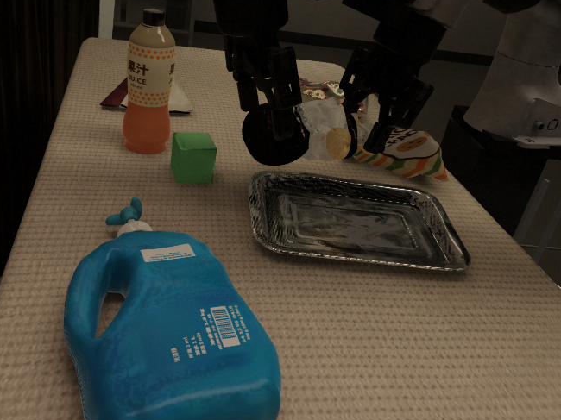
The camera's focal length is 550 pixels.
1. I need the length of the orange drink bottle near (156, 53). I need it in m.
0.178 m
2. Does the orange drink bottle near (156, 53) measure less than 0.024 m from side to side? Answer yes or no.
no
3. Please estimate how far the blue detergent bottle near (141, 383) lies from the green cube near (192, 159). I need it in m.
0.377 m
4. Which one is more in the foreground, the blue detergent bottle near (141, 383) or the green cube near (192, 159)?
the blue detergent bottle
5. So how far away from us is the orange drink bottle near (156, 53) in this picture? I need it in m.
0.707 m
